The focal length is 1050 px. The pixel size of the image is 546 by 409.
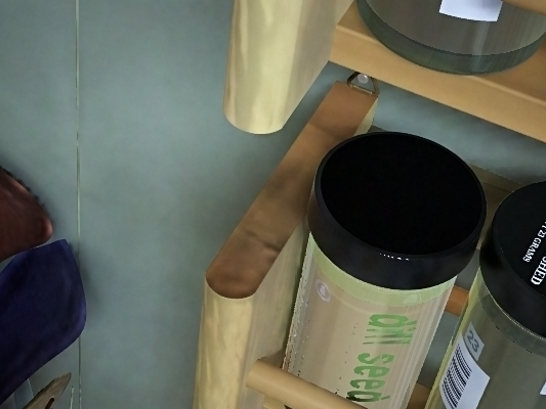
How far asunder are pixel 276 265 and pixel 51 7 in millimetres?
151

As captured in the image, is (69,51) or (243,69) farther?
(69,51)

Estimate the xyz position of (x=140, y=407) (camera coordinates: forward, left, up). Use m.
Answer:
(0.551, 0.069, -0.107)

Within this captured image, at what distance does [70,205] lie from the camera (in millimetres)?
460

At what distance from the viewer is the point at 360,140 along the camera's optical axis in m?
0.300

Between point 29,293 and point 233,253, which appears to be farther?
point 29,293

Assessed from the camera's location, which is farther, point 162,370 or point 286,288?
point 162,370

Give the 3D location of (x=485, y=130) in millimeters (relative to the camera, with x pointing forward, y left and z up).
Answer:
(333, -68, 24)

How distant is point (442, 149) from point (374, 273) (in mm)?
47

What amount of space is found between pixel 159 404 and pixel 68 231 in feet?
0.386

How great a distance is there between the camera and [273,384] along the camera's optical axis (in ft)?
1.045

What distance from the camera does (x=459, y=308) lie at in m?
0.359

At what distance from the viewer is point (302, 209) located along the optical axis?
0.304 metres

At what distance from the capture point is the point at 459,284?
0.384 meters

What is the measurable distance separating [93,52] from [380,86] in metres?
0.114

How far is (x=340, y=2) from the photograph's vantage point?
246 mm

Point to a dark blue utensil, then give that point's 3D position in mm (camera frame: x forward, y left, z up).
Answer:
(27,333), at (490, 115, -60)

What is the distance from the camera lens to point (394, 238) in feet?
0.908
